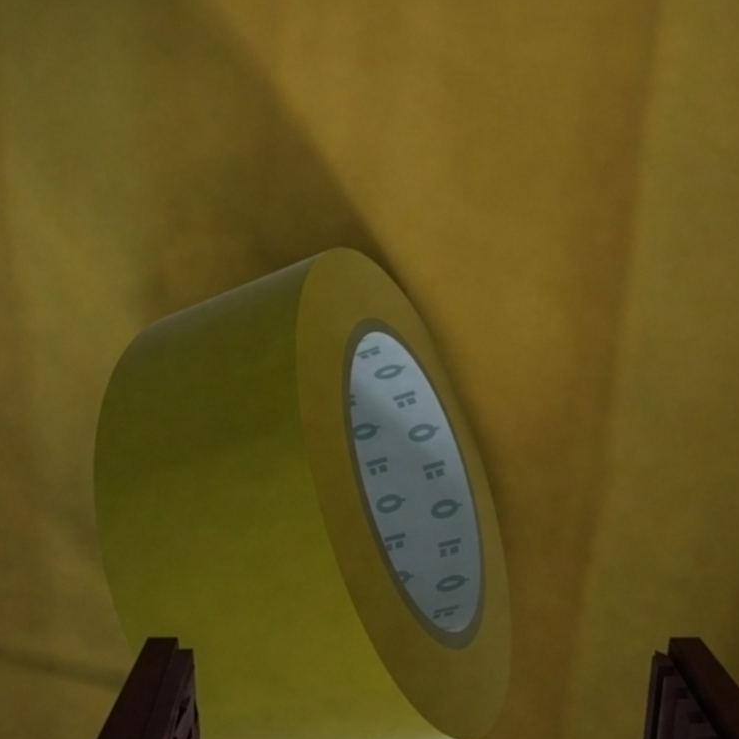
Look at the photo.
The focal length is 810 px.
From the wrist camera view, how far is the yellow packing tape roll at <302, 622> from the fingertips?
5 centimeters
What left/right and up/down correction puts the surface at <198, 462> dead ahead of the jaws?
4 centimeters left and 1 centimeter up
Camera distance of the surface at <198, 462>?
16 centimeters
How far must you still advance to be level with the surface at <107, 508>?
7 centimeters
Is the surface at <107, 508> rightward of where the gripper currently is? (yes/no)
no
